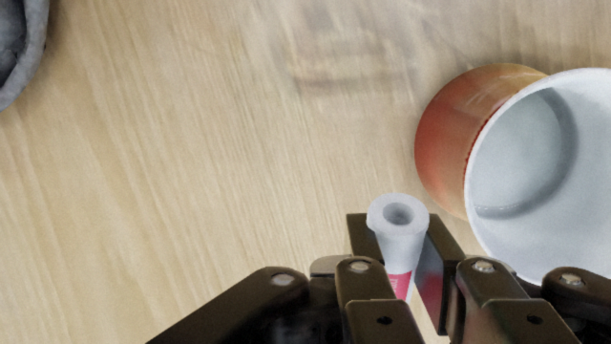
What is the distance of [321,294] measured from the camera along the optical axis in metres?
0.124

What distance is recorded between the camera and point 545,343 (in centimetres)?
9.0

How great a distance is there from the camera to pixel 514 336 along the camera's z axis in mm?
92

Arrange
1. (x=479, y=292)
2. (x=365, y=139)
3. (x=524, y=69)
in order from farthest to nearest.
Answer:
(x=365, y=139) > (x=524, y=69) > (x=479, y=292)

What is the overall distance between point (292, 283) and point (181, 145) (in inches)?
7.84

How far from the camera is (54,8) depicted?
0.284m

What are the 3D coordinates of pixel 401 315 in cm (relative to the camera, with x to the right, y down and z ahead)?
(1.8, 2.6, 9.8)

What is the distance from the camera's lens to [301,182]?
30.7 cm

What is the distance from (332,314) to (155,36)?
0.217m

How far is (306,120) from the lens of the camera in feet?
0.983

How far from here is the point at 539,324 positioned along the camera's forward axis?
9.7cm

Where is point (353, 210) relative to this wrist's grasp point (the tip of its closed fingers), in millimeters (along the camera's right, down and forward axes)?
(1, 0, 139)

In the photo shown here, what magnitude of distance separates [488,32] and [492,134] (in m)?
0.055

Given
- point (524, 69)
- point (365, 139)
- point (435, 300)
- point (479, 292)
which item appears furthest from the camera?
point (365, 139)

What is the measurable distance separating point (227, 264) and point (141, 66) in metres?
0.123

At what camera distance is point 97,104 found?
0.296 meters

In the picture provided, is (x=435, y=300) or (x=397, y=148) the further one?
(x=397, y=148)

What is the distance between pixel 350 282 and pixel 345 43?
0.198 metres

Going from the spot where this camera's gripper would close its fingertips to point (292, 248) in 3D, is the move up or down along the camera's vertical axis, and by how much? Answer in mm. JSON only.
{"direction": "down", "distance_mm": 23}

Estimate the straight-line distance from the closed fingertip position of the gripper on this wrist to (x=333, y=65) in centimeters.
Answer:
14.6

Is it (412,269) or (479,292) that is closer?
(479,292)

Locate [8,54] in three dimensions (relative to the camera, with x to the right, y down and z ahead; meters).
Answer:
(-0.145, -0.057, 0.259)

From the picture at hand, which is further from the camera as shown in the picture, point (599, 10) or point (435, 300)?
point (599, 10)

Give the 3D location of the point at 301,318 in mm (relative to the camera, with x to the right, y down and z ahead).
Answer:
(-1, 32, 117)

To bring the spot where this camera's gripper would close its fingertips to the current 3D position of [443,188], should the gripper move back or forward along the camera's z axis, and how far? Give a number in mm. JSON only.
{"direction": "forward", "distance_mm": 97}

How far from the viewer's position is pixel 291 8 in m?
0.286

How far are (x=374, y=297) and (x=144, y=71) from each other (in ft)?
0.732
